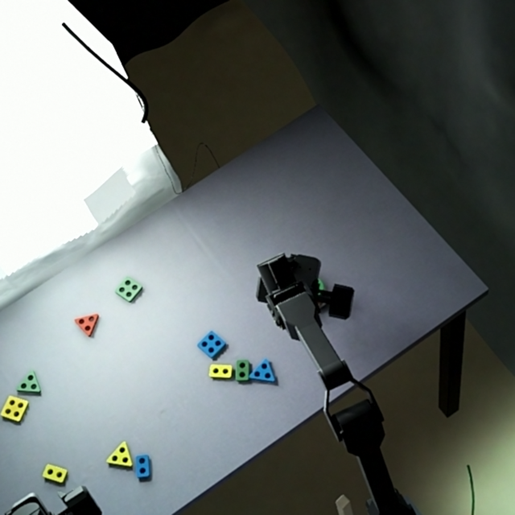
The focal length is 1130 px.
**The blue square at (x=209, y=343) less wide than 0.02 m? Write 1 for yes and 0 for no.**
0

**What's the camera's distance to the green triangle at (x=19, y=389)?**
2.33 m.

